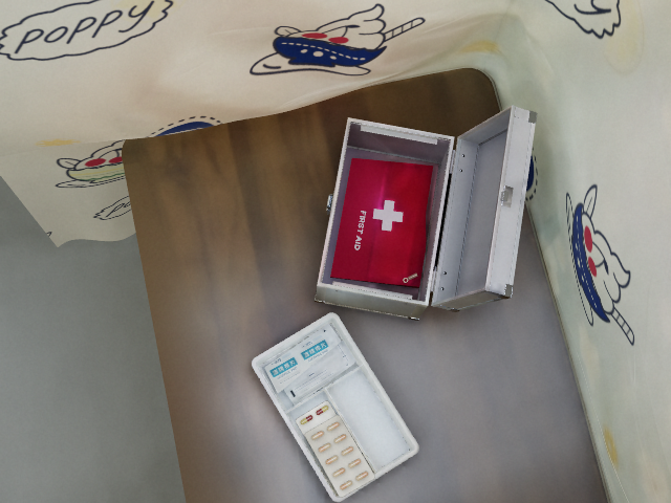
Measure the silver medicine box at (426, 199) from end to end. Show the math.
Real size ~ 27.5 cm
Edges: (410, 319), (435, 133)
Apparent size = sqrt((435 - 410)**2 + (319 - 133)**2) = 188 px
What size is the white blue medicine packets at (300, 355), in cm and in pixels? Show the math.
Real size ~ 11.8 cm
Edges: (271, 380), (333, 329)
Apparent size = sqrt((333 - 271)**2 + (380 - 329)**2) = 80 px
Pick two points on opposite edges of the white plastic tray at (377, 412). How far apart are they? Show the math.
Real size ~ 23.9 cm
Edges: (291, 335), (378, 477)
Apparent size = sqrt((378 - 291)**2 + (477 - 335)**2) = 167 px
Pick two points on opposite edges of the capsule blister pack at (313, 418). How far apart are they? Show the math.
Real size ~ 5.7 cm
Edges: (299, 428), (331, 406)
Apparent size = sqrt((331 - 299)**2 + (428 - 406)**2) = 39 px
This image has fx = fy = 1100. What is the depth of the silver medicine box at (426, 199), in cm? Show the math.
Depth = focal length * real size / apparent size = 1100 * 27.5 / 188 = 160.9 cm
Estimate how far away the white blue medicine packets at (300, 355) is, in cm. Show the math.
Depth = focal length * real size / apparent size = 1100 * 11.8 / 80 = 162.2 cm
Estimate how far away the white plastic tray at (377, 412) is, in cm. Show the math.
Depth = focal length * real size / apparent size = 1100 * 23.9 / 167 = 157.4 cm
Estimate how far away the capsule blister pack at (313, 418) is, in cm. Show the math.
Depth = focal length * real size / apparent size = 1100 * 5.7 / 39 = 160.8 cm
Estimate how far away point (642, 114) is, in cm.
124.8
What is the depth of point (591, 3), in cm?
132.6
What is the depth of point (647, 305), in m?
1.261
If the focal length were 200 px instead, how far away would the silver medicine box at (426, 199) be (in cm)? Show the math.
Depth = focal length * real size / apparent size = 200 * 27.5 / 188 = 29.3 cm
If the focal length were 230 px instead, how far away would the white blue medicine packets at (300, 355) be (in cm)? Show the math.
Depth = focal length * real size / apparent size = 230 * 11.8 / 80 = 33.9 cm
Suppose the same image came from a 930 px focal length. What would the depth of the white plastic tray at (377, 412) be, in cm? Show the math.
Depth = focal length * real size / apparent size = 930 * 23.9 / 167 = 133.1 cm
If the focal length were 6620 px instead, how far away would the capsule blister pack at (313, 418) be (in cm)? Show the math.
Depth = focal length * real size / apparent size = 6620 * 5.7 / 39 = 967.5 cm
